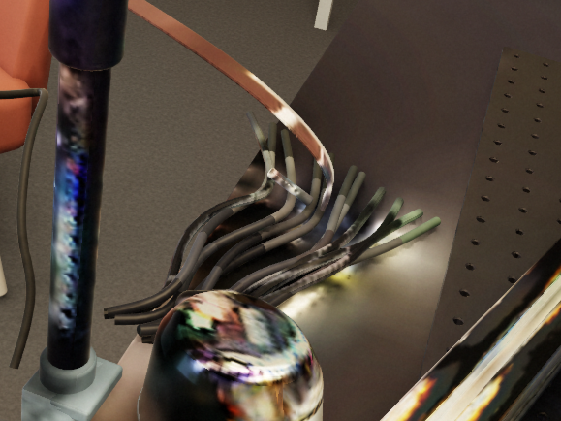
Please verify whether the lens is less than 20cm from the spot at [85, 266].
Nope.
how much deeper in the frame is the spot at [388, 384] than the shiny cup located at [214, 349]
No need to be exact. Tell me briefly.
Depth difference is 8cm.
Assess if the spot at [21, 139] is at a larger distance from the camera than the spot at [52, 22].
Yep.
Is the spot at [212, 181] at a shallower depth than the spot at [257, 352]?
Nope.
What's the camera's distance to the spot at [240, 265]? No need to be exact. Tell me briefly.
Estimated at 55cm.
